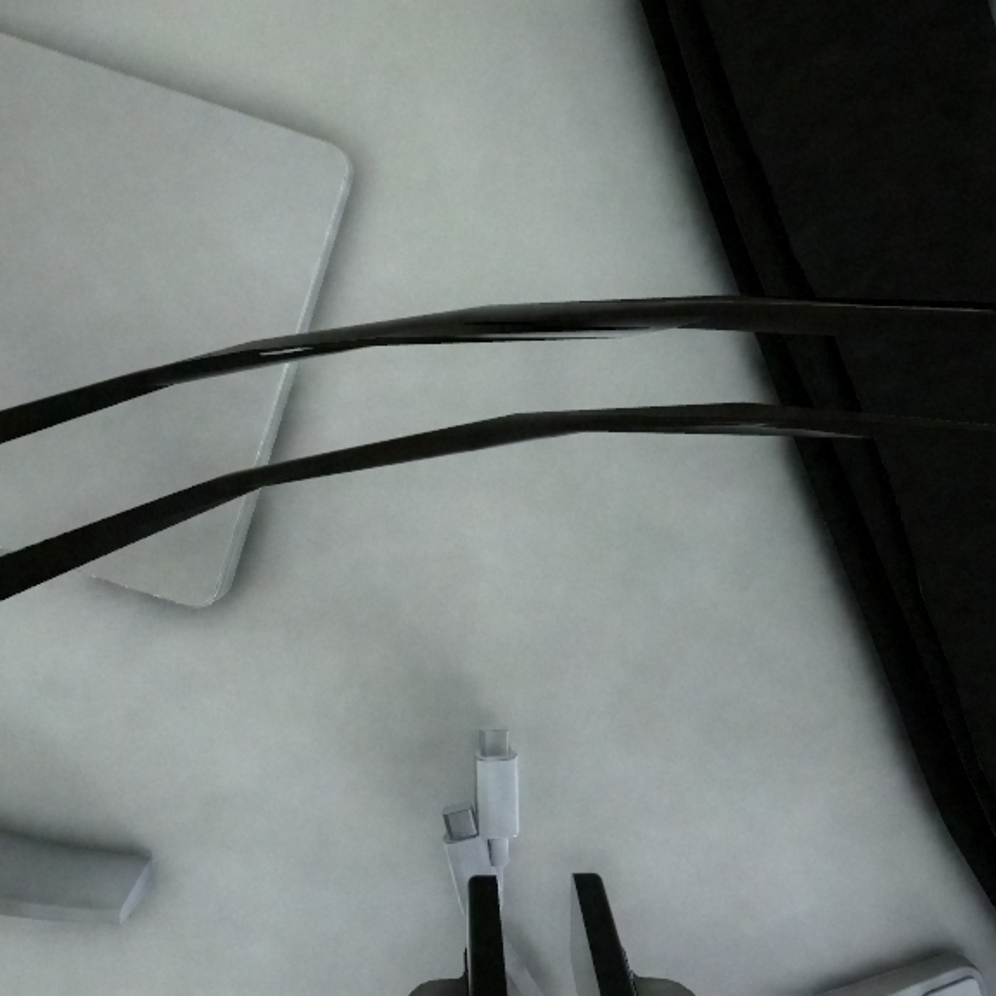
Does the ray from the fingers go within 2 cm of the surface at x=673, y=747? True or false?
false

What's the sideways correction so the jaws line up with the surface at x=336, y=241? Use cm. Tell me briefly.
4.9 cm left, approximately.

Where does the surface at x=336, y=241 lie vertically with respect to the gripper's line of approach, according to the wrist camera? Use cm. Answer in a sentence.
Move 15.9 cm up.

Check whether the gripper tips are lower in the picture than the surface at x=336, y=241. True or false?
True.

